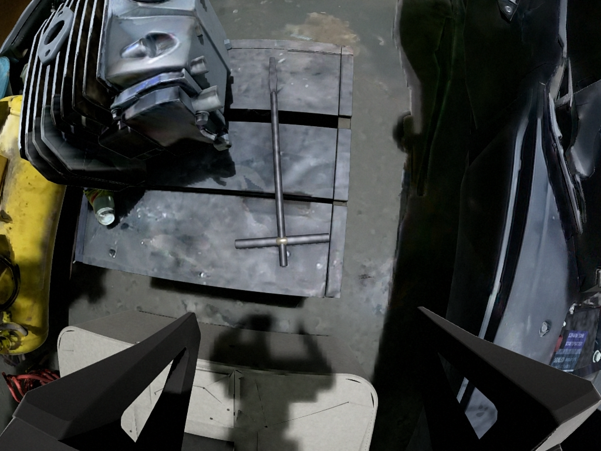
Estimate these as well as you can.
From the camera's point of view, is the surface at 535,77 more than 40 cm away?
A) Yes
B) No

B)

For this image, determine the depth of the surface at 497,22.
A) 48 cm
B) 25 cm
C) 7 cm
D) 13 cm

B)

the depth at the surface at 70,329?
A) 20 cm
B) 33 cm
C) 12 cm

B)

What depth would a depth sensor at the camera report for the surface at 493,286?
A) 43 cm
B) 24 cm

B)

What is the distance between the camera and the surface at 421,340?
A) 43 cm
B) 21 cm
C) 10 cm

C)

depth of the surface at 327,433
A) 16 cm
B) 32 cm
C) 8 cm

B)

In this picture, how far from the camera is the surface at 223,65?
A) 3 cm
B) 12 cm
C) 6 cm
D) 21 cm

D)

